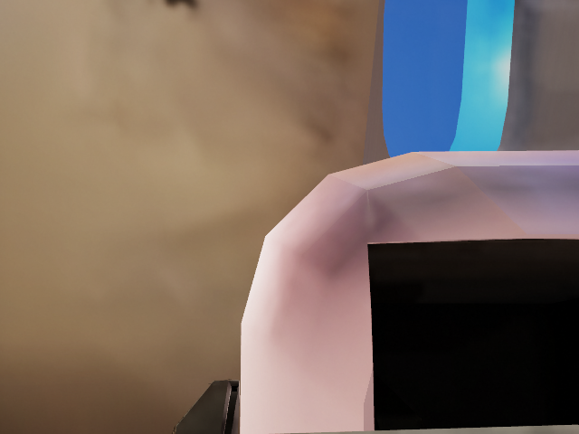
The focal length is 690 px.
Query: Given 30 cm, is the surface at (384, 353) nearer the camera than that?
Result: Yep.
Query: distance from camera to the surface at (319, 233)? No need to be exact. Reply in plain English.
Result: I'd estimate 11 cm.
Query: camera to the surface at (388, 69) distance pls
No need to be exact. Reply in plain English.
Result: Somewhere near 36 cm.
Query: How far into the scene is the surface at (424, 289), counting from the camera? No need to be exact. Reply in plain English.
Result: 17 cm from the camera.
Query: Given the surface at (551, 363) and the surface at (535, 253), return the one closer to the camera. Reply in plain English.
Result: The surface at (535, 253), it seems.
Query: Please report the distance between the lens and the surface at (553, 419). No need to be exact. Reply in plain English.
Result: 21 cm or so.
